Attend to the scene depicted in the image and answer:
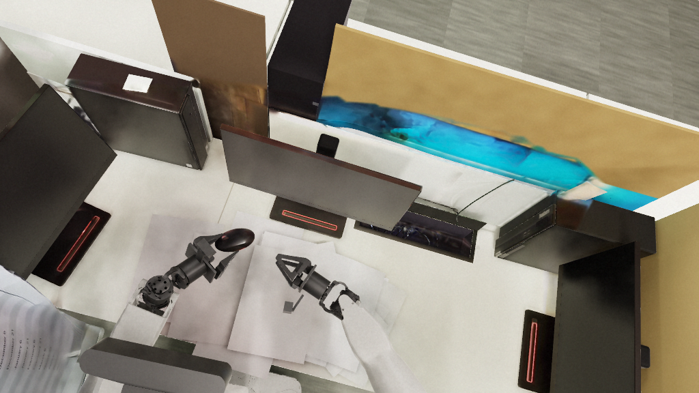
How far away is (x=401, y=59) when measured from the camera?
3.131ft

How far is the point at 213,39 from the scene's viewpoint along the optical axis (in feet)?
3.332

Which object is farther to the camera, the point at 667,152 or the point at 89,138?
the point at 89,138

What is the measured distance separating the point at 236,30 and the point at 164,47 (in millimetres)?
721

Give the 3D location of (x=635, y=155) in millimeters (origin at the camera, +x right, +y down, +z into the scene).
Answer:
(673, -96, 1066)

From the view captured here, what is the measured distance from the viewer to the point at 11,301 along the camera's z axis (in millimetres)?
982

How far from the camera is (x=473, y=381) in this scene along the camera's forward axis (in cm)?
129.6

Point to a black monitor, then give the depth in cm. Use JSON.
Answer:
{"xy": [564, 351], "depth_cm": 120.5}

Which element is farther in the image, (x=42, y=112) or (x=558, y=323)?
(x=558, y=323)

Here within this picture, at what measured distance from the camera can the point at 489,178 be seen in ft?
4.040

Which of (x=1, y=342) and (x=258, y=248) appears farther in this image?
(x=258, y=248)

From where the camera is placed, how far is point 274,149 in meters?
1.053

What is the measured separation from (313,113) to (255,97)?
0.158 m

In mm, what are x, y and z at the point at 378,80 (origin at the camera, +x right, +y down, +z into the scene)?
(67, -266, 1041)

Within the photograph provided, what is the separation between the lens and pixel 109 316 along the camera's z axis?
1.214 m

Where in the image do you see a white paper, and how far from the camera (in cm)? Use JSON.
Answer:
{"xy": [259, 222], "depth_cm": 137.2}

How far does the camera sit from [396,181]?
1.050m

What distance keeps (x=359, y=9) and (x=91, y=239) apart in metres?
2.065

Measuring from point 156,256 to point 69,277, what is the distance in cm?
22.6
